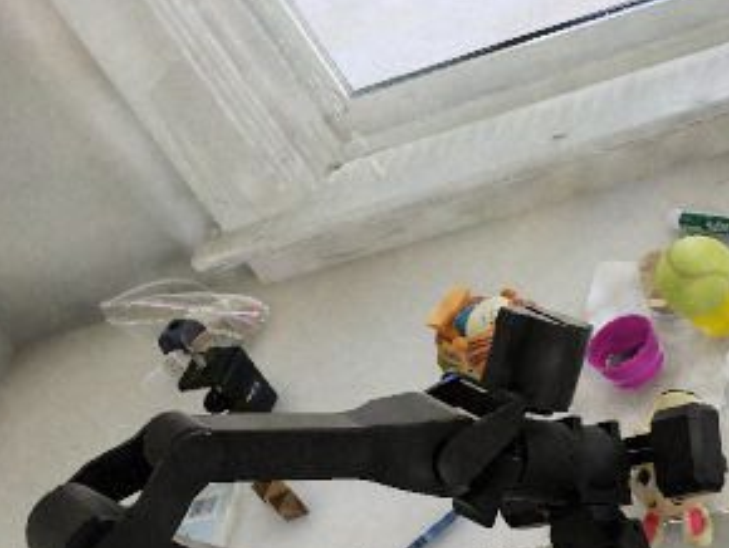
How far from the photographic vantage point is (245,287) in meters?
2.437

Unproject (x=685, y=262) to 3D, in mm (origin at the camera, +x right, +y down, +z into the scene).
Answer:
(244, -9, 1913)

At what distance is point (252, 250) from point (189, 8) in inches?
9.64

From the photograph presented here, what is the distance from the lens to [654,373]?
6.419ft

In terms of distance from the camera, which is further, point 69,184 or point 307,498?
point 69,184

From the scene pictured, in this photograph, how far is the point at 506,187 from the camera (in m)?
2.258

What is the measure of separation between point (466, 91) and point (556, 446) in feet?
2.102

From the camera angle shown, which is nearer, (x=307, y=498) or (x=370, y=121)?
(x=307, y=498)

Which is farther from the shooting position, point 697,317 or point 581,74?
point 581,74

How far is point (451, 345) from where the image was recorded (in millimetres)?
2082

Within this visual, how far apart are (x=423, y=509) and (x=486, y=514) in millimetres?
337

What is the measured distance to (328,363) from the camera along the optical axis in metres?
2.253

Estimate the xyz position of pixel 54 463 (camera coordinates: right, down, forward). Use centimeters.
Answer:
(-29.7, 18.1, 238.0)

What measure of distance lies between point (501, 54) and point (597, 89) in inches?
3.59

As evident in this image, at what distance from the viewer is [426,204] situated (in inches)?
89.46

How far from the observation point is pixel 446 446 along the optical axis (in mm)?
1629

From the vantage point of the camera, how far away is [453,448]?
5.354ft
